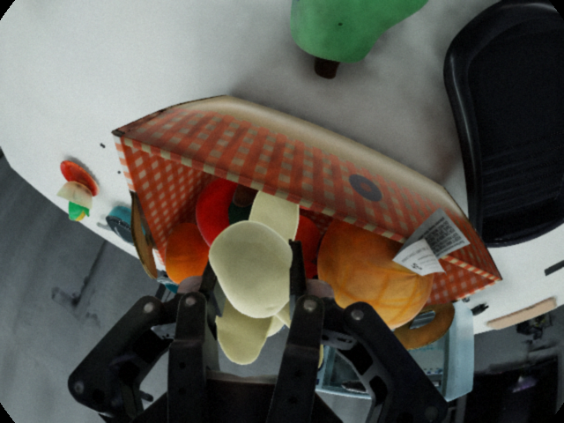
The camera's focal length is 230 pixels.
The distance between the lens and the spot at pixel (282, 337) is 116.4 centimeters.
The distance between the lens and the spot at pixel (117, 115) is 20.1 centimeters.
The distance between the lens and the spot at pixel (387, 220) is 10.4 centimeters.
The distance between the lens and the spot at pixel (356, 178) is 12.1 centimeters.
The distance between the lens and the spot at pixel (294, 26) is 9.2 centimeters.
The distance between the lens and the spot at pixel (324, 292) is 9.7 centimeters.
